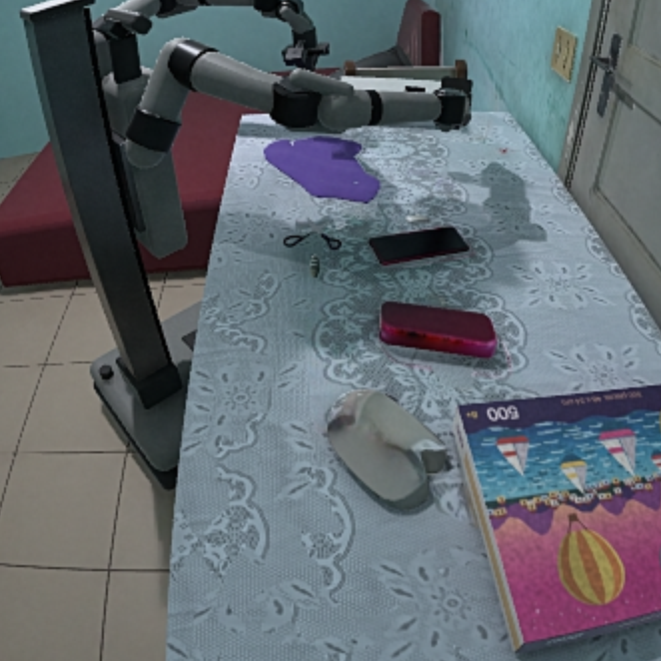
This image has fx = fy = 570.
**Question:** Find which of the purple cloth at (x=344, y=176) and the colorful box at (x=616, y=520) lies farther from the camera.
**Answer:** The purple cloth.

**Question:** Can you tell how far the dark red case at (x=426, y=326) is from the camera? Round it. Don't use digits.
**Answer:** Eighty-one centimetres.

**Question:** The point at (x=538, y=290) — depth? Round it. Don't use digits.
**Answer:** Ninety-two centimetres.

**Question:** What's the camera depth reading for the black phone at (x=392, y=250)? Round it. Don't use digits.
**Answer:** Ninety-nine centimetres.

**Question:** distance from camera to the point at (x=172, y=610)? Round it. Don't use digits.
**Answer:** Fifty-five centimetres.

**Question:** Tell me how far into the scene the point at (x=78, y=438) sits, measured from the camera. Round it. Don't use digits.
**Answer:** One hundred sixty-five centimetres.

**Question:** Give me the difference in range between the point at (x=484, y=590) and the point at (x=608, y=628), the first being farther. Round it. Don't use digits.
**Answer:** Eight centimetres.

